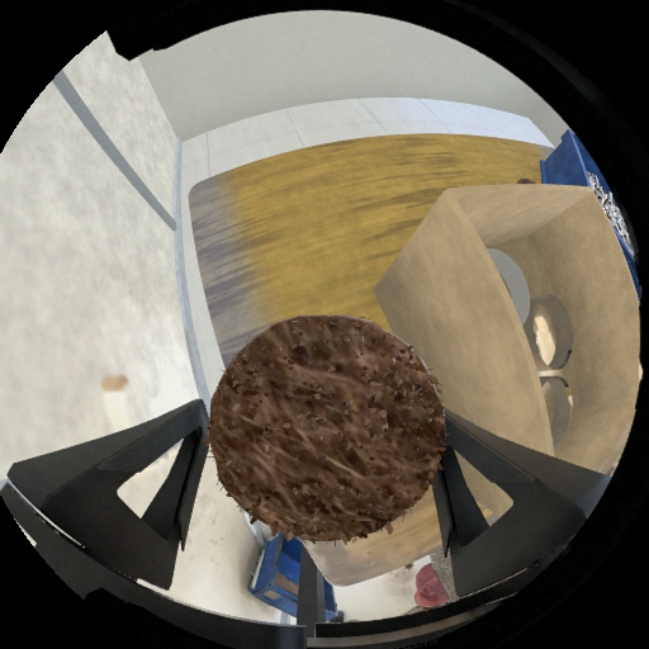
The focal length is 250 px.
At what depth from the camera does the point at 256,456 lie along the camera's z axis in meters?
0.07

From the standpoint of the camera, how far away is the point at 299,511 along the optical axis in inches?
2.71

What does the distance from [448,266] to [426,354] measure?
9.5 cm

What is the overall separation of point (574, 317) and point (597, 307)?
0.04 m

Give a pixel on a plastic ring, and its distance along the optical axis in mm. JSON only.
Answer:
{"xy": [559, 313], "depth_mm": 211}

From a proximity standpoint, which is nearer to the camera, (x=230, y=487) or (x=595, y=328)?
(x=230, y=487)

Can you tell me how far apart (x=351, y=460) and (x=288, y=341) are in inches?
1.76

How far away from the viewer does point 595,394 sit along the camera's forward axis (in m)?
0.18

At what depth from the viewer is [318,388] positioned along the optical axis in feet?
0.26

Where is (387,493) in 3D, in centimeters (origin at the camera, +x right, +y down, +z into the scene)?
(2.2, 5.8, 7.2)

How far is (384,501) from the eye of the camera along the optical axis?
0.07 meters

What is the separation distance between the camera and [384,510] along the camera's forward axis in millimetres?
71

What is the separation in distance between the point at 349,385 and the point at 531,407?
0.372 feet

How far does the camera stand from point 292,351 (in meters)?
0.08

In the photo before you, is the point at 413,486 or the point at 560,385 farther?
the point at 560,385

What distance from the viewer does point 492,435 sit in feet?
0.21

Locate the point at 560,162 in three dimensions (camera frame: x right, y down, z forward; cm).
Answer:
(48.5, -33.2, 27.4)

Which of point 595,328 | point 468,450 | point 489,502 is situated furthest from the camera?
point 595,328
